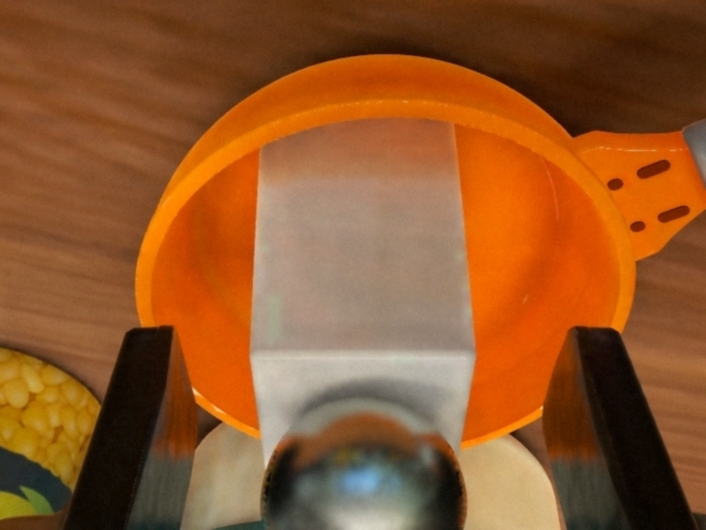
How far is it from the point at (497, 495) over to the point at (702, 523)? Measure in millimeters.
Approximately 110 millimetres
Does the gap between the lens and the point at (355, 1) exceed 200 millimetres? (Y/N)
N
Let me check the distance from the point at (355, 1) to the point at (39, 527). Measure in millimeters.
Approximately 91 millimetres
